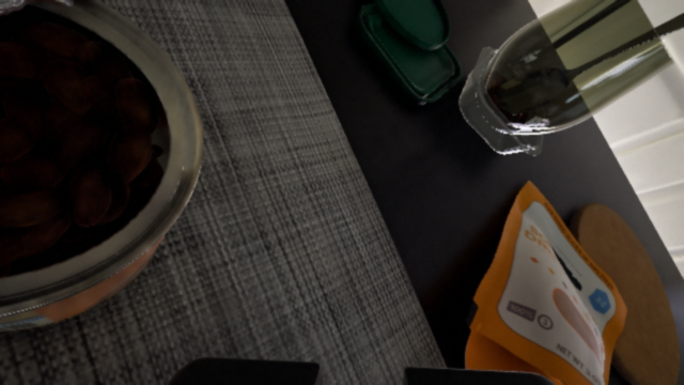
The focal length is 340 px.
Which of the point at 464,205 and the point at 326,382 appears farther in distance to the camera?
the point at 464,205

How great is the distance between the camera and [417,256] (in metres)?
0.216

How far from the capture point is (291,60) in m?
0.210

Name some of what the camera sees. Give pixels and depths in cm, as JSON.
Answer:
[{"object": "almond", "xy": [67, 77], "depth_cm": 9.7}, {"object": "small clear tub", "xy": [475, 97], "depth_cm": 28.1}, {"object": "orange snack pouch", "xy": [566, 302], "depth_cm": 21.6}, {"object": "clear glass", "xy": [625, 51], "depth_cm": 21.6}]

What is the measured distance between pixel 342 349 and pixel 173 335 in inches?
3.00

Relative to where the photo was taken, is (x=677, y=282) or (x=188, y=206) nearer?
(x=188, y=206)

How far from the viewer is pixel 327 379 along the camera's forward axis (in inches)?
6.21

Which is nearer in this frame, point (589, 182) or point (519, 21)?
point (589, 182)

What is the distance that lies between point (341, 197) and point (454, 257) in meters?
0.095

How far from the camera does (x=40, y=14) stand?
0.323 ft

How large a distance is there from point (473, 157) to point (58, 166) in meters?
0.271

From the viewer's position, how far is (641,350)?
312mm

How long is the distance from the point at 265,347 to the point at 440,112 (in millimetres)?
222

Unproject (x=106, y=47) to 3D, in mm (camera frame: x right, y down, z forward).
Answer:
(-70, -43, 102)

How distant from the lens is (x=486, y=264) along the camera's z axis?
25.0 centimetres

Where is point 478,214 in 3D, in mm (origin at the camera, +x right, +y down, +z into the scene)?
(105, 17, 265)

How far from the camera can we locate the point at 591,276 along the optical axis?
29.9 cm

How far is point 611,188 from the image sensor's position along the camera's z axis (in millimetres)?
435
